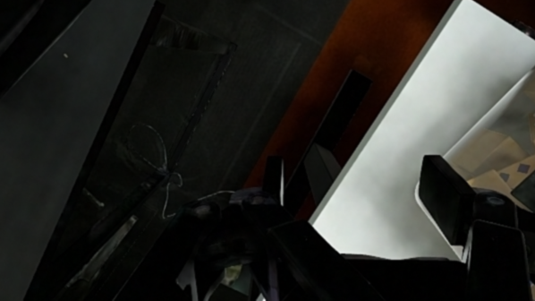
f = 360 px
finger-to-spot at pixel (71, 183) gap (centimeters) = 35
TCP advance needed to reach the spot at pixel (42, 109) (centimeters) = 20
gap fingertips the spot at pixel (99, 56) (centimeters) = 31
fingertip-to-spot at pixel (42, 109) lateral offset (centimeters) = 29 left
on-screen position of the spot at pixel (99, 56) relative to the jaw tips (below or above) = above
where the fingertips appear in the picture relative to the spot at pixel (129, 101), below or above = below
